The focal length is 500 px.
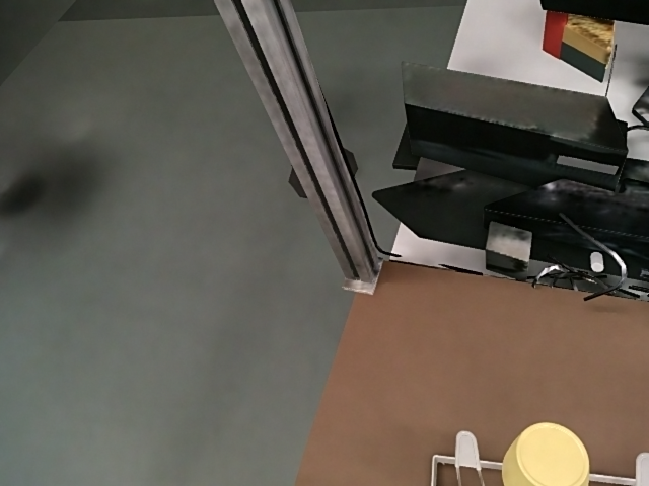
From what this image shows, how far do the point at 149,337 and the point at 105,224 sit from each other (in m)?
0.601

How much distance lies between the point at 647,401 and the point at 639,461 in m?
0.183

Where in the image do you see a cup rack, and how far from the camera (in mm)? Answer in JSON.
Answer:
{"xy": [465, 449], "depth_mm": 449}

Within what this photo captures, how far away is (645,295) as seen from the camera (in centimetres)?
62.8

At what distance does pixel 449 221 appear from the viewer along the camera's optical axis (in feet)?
2.493

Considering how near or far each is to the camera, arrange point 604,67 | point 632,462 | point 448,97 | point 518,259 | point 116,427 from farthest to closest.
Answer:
point 116,427
point 604,67
point 448,97
point 518,259
point 632,462

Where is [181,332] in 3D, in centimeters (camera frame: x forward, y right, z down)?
(163.6, -46.6, 29.2)

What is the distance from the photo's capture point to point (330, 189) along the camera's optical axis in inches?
21.52

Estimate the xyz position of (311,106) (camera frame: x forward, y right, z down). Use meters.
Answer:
(0.463, -0.012, -0.126)

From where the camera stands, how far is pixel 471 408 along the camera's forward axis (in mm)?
602

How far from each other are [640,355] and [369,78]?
1711 mm

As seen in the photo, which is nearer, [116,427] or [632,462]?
[632,462]

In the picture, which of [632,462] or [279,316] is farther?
[279,316]

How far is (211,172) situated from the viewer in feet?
6.610

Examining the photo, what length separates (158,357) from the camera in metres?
1.605

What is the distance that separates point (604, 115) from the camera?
650 millimetres

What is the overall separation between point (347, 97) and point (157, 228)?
91.5 centimetres

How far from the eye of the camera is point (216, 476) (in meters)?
1.355
